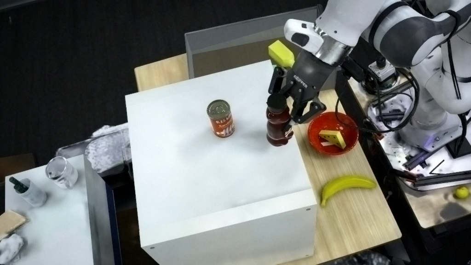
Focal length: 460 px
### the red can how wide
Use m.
0.05

